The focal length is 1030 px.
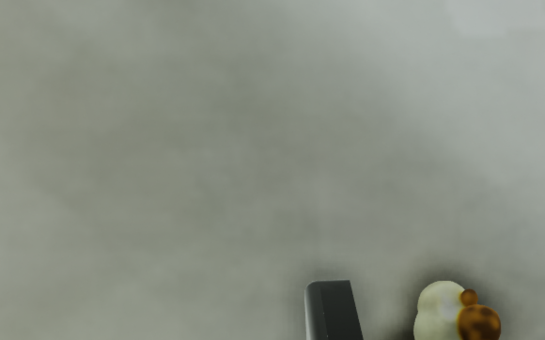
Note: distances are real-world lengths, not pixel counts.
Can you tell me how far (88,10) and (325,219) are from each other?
52 mm

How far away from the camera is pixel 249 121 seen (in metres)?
0.171

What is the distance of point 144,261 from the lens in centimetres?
17.8

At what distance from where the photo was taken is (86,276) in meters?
0.179

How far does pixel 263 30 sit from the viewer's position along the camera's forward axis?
16.7 centimetres

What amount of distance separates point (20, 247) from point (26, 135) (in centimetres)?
2.0

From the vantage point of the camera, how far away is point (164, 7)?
166 millimetres

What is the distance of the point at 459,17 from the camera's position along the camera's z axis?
0.167 m

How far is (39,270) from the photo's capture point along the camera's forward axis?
0.584 feet

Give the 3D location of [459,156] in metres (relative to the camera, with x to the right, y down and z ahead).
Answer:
(0.032, -0.002, 0.174)

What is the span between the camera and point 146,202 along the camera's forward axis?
0.574ft

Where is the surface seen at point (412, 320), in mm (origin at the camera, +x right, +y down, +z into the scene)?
(25, 27, 182)

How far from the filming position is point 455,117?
0.172 m

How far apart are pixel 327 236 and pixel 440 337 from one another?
0.085ft

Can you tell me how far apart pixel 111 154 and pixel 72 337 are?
35 millimetres

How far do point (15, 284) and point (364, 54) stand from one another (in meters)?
0.072

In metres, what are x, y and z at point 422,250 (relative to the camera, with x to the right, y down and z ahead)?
(0.026, 0.014, 0.178)
